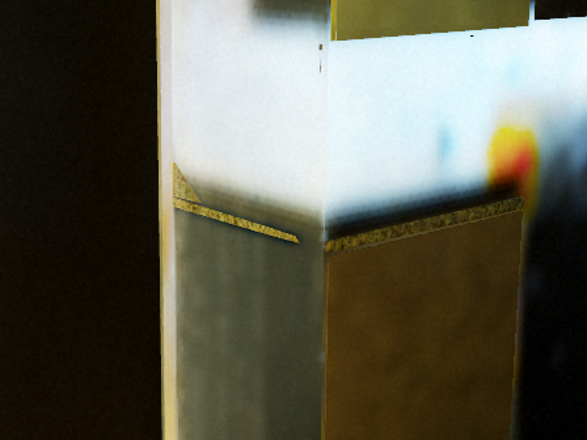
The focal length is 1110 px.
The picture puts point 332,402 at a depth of 9.2 ft.
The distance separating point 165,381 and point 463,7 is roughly 4.4 ft.
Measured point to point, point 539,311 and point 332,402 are 2.8 ft apart.
